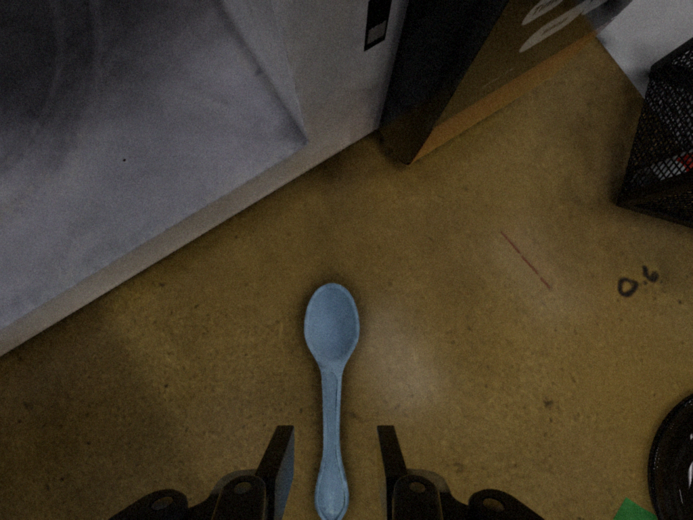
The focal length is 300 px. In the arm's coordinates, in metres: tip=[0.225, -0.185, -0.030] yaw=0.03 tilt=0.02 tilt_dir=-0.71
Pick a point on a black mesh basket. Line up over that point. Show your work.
Black mesh basket: pixel (685, 179)
Where the gripper would land: (337, 397)
Offset right in the image ≈ 0.185 m
Offset up in the image ≈ 0.124 m
Image right, in the arm's axes = (cos(yaw), sin(yaw)) = (cos(0.03), sin(0.03)) = (1.000, 0.030)
Image up, in the arm's axes = (-sin(yaw), cos(yaw)) = (-0.030, 1.000)
Move = offset right × image right + offset up × image up = 0.185 × (1.000, 0.030) + 0.124 × (-0.030, 1.000) = (0.181, 0.130) m
Target = tip + move = (0.225, -0.185) + (0.181, 0.130) = (0.406, -0.055) m
Length of the move = √(0.181² + 0.130²) = 0.223 m
Lined up before moving (within 0.02 m)? 0.223 ≥ 0.02, so no
